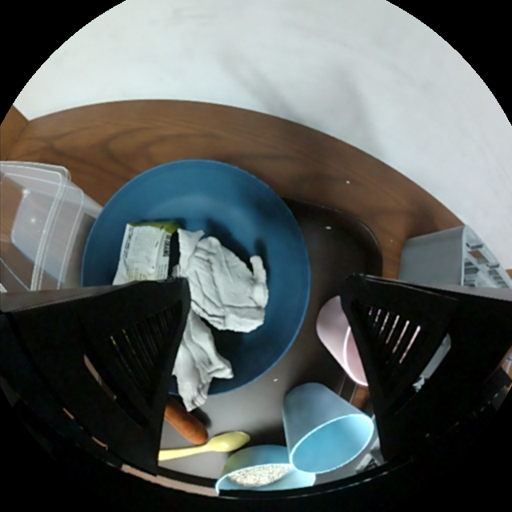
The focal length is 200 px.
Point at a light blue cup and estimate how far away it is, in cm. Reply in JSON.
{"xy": [312, 418], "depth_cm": 11.4}
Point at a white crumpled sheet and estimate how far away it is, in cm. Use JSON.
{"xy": [218, 283], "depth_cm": 15.7}
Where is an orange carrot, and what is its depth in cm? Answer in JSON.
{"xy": [189, 423], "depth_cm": 14.6}
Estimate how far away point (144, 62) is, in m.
0.15
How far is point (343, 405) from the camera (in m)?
0.12
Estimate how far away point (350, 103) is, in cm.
16.9
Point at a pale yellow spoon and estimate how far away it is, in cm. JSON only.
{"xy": [222, 443], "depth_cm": 15.5}
